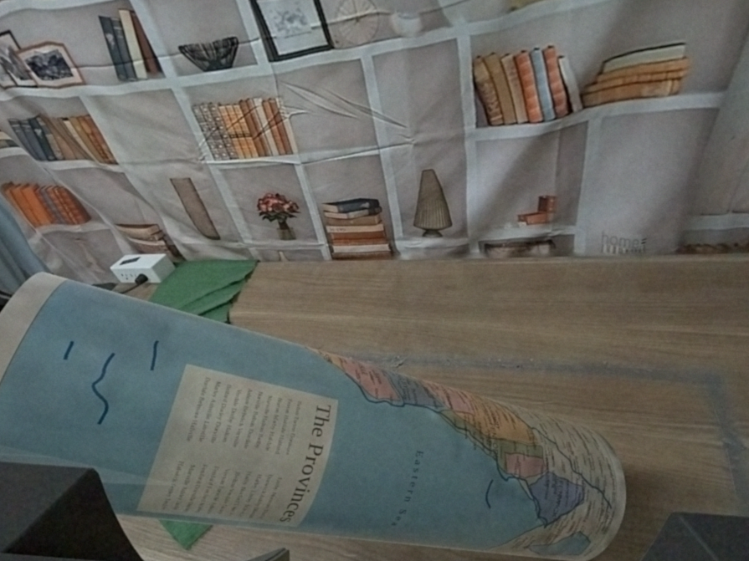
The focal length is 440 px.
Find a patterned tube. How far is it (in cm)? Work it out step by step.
Position in the image: (417, 466)
Edges: (266, 529), (317, 349)
Size in the image = √((317 − 266)² + (529 − 349)²) = 187 px
Actual size ≈ 11.3 cm
Distance = focal length × actual size / size in the image = 440 × 11.3 / 187 = 26.6 cm
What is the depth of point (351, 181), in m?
0.84
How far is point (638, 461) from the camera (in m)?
0.51
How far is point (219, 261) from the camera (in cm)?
109.5
